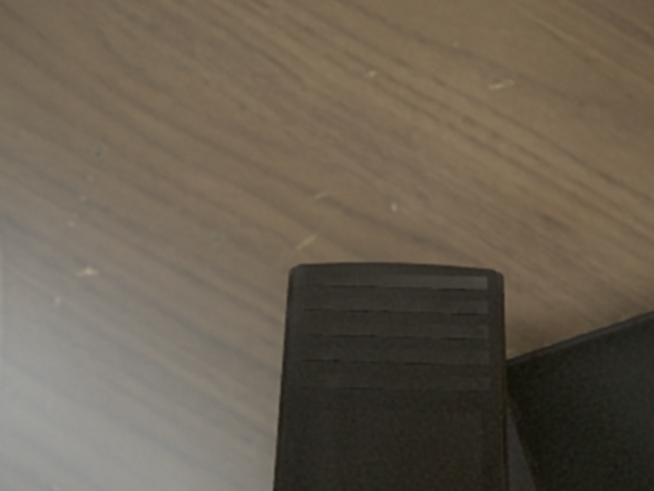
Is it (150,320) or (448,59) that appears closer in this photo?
(150,320)

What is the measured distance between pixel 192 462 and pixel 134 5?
0.145m

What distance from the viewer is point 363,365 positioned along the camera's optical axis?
16.9 centimetres

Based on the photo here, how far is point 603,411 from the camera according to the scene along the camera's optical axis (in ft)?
1.000

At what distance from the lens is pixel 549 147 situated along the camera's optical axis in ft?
1.056

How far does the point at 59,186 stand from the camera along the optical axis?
310mm

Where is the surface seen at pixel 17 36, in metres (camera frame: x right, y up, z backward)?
(-0.097, 0.066, -0.317)

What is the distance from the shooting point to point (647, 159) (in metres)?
0.323

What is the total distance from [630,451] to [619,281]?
5.3cm

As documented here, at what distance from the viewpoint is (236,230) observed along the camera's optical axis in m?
0.310

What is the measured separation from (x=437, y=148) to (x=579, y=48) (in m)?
0.061

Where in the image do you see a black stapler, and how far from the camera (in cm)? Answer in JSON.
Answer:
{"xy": [364, 484], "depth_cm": 15.9}

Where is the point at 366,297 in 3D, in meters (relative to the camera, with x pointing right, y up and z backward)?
(0.007, -0.009, -0.175)

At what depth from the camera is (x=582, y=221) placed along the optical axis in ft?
1.043

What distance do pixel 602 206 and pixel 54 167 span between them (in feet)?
0.572

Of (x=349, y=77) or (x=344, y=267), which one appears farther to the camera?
(x=349, y=77)

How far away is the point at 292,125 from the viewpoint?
318mm
